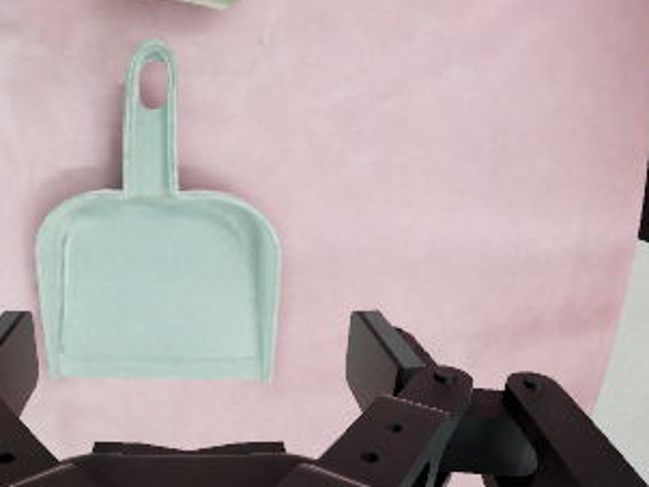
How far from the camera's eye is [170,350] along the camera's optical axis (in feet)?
1.084

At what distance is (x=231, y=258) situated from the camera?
1.064 feet

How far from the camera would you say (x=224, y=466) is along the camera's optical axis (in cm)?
7.7

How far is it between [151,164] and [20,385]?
0.604 feet

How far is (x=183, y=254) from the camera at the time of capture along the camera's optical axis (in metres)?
0.318

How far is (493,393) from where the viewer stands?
11.2 cm

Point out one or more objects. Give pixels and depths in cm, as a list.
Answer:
- green dustpan (119, 260): 31.1 cm

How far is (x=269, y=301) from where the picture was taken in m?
0.322

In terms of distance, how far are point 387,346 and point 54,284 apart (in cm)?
24.7

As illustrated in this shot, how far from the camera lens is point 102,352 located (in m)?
0.322

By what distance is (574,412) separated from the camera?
9.5cm

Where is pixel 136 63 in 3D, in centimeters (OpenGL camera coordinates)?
(-9.0, 9.0, -25.0)

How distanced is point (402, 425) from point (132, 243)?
26.2 cm

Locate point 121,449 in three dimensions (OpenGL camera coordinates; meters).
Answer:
(-0.031, -0.033, -0.079)
